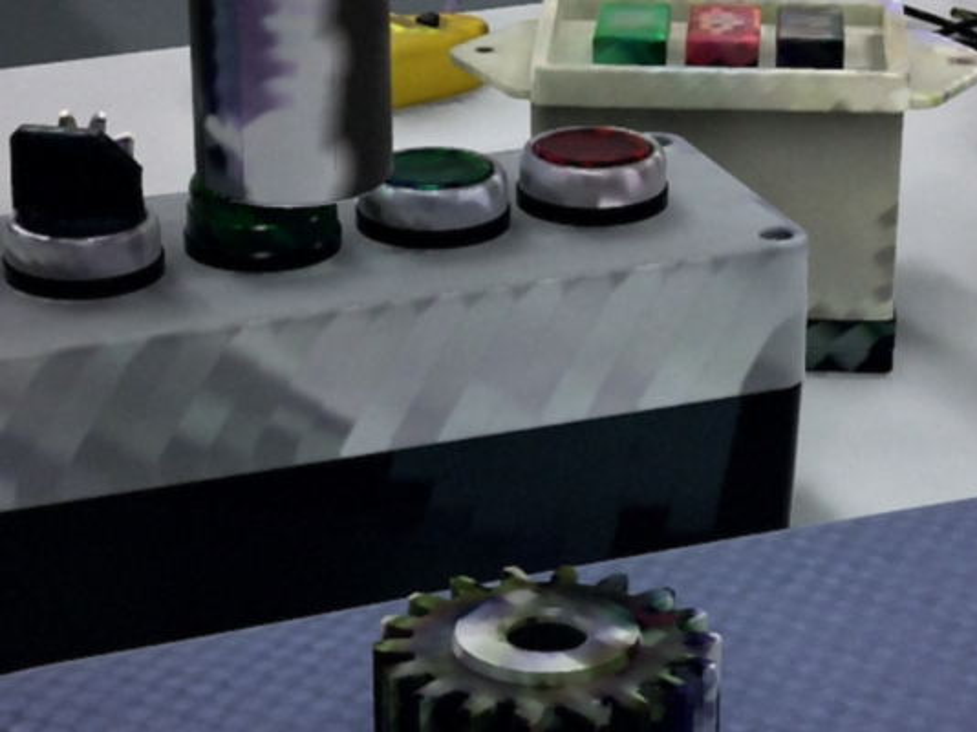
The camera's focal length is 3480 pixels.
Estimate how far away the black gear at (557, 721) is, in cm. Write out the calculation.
Real size ≈ 4.9 cm
Edge pixels: (373, 721), (719, 721)
Size in the image = 719 − 373 = 346 px
Depth = focal length × real size / size in the image = 3480 × 4.9 / 346 = 49.3 cm
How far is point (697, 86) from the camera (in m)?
0.74
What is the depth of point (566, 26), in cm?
78.2
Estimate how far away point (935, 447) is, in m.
0.74
